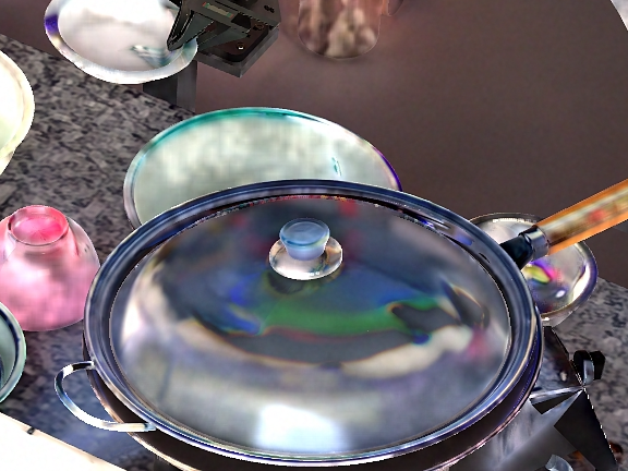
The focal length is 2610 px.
1. Please report the distance between the lens and the dark domed wok lid at (255, 377). Use m. Just the number.
2.01
2. In this picture, how far from the camera is the spot at (159, 32) (m)? Just the number.
2.53
3. how far away is the spot at (349, 245) from the camera in this shot
Use m. Just the number.
2.11
4. Check: the spot at (470, 250) nearer than 1.1 m to camera?
No.
